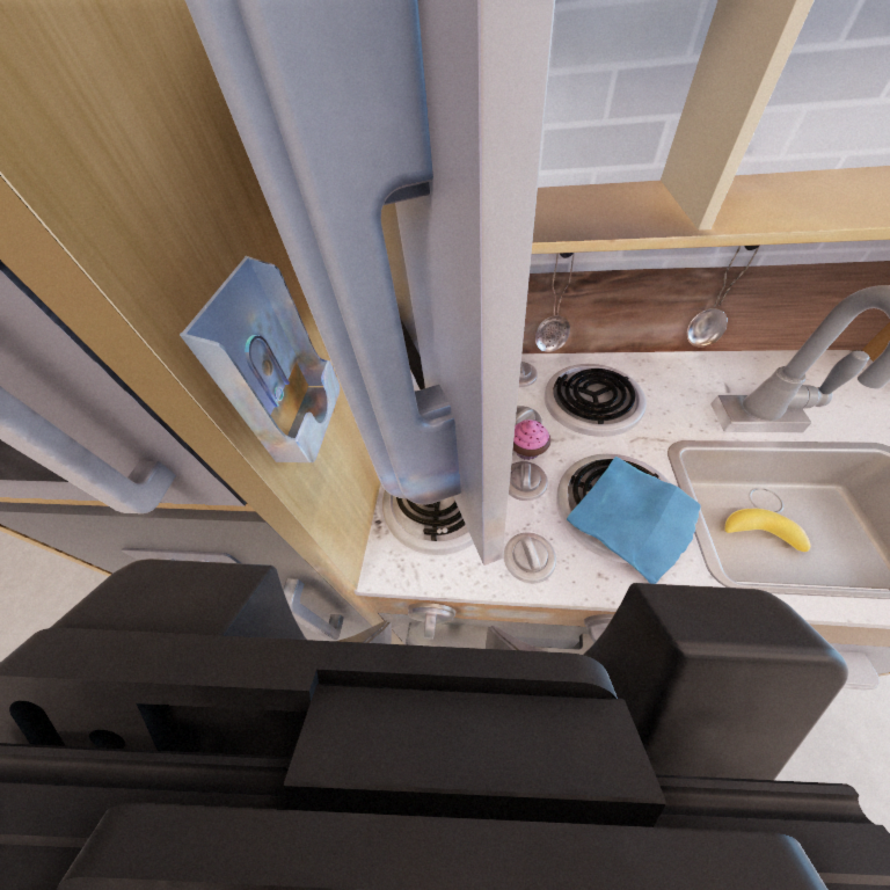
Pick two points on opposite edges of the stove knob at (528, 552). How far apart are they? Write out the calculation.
Real size ≈ 3.5 cm
Opposite edges: (518, 542), (543, 567)
Apparent size = sqrt((543 - 518)^2 + (567 - 542)^2) = 35 px
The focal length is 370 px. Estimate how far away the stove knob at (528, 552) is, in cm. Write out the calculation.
Depth = focal length * real size / apparent size = 370 * 3.5 / 35 = 37.0 cm
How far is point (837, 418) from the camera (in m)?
0.47
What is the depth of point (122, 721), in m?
0.04
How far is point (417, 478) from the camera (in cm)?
12.8
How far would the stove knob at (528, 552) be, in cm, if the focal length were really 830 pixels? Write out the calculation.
Depth = focal length * real size / apparent size = 830 * 3.5 / 35 = 83.0 cm
